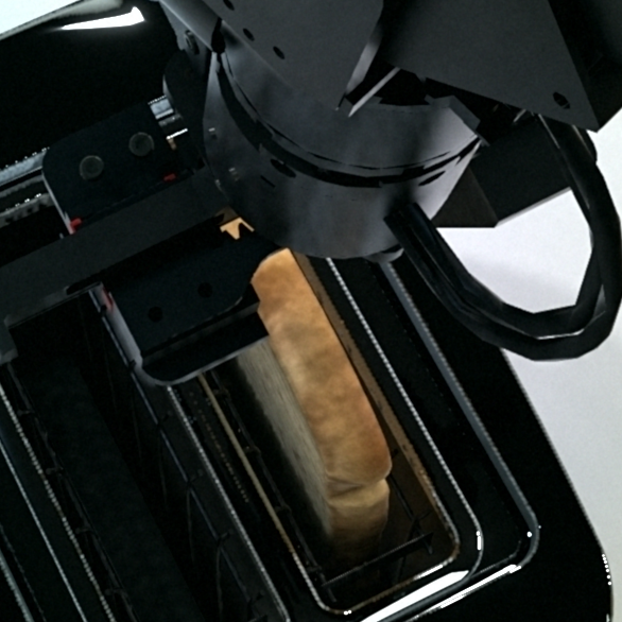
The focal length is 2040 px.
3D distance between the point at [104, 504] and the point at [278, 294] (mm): 158
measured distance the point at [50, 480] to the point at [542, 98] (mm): 465
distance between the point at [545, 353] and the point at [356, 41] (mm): 102
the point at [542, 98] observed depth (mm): 279
